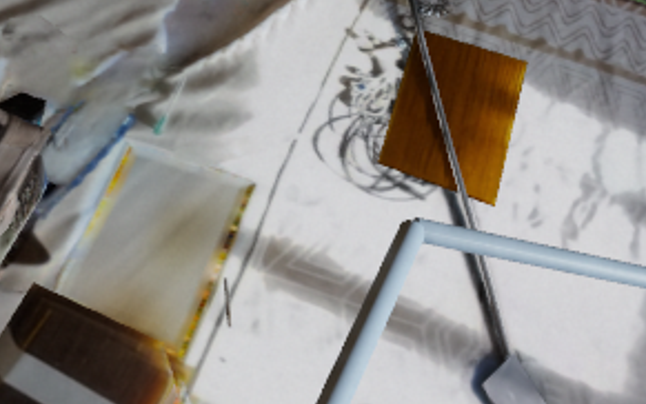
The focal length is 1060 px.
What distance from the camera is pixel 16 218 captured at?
832mm

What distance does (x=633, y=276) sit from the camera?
0.731m

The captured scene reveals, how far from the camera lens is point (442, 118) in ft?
3.053

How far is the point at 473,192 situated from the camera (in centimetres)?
90.2

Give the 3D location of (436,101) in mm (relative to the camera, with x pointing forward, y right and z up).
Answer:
(940, 101, 90)

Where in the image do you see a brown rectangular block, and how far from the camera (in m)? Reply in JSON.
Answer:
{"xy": [76, 382], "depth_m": 0.769}

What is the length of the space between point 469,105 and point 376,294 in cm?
35.1

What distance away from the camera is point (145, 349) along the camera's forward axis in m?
0.785

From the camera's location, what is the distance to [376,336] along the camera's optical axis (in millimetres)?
629

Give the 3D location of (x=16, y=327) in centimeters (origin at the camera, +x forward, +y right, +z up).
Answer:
(78.7, -21.6, -8.9)

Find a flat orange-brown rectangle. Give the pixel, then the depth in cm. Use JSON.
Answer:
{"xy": [489, 109], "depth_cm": 94.7}

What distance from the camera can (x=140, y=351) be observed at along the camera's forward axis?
0.784 meters

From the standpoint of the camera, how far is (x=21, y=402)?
760 millimetres
